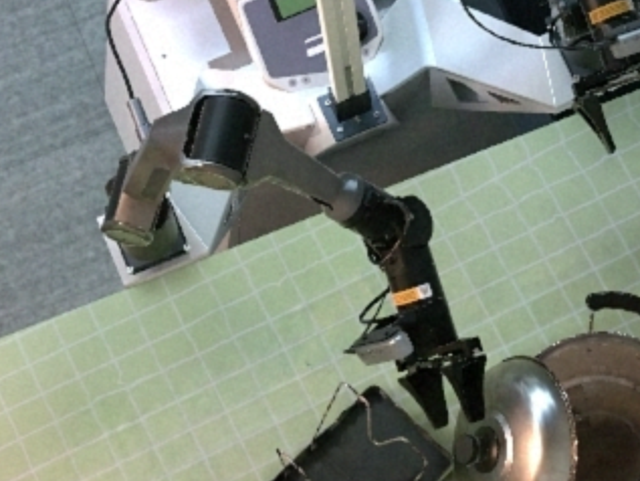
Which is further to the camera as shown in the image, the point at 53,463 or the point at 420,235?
the point at 53,463

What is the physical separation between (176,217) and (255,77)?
23.7cm

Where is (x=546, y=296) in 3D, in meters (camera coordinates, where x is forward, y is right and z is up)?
(2.815, 0.273, -0.067)

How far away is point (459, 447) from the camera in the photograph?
262.6cm

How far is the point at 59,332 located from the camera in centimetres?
284.8

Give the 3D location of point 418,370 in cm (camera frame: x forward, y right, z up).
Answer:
(264.8, 11.2, -14.8)

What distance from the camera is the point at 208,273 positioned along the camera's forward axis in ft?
9.381

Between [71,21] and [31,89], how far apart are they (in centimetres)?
13.6

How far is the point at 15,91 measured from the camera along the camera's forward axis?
149.50 inches

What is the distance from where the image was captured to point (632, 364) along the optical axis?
8.910 feet

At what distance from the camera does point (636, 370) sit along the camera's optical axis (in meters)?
2.729

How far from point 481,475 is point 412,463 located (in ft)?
0.441

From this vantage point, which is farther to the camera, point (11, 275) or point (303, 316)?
point (11, 275)

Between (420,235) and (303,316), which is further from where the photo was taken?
(303,316)

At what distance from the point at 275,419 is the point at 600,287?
1.386ft

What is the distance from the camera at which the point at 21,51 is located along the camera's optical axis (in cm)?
382.2

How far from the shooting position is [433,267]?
2.608 meters

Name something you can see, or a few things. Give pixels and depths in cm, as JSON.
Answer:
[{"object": "silver pot lid", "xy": [519, 473], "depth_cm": 258.8}, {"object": "dark grey rack", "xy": [374, 447], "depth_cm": 276.3}]
